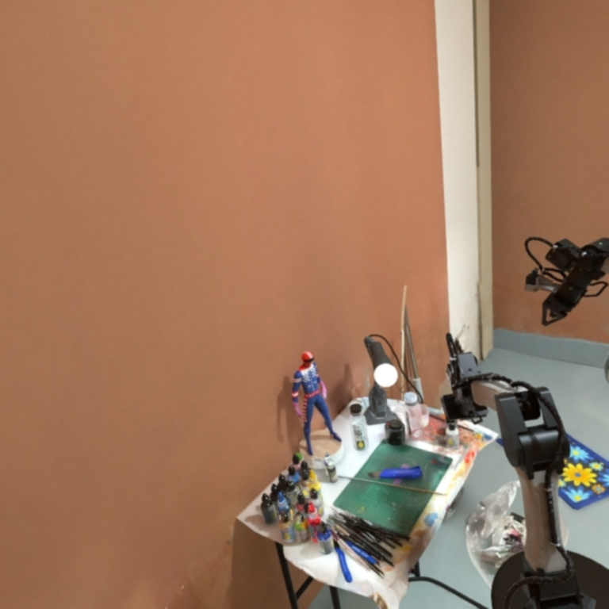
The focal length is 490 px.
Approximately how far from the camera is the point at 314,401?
139.2cm

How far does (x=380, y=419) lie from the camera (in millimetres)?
1592

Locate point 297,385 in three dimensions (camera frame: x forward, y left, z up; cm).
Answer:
(135.0, 1.9, -22.5)

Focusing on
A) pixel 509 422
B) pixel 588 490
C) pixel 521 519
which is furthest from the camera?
pixel 588 490

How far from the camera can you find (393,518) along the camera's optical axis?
1229 mm

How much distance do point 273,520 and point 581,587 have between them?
33.28 inches

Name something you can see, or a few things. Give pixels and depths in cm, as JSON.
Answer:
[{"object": "pole", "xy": [416, 384], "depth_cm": 200.8}, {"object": "clear tall bottle", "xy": [361, 432], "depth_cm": 145.0}, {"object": "green cutting mat", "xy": [373, 507], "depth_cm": 127.2}]

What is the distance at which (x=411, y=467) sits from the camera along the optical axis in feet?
4.535

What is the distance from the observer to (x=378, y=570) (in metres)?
1.106

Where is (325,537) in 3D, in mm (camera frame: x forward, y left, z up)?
(1147, -49, -546)

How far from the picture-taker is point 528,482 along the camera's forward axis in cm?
84.1

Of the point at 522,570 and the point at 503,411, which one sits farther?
the point at 522,570

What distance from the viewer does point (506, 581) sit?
135.7 cm

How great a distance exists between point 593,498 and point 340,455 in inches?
51.04

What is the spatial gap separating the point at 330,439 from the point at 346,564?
0.408 metres

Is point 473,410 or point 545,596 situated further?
point 473,410

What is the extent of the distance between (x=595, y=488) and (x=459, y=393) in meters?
1.446

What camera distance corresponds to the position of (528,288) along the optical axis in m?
1.393
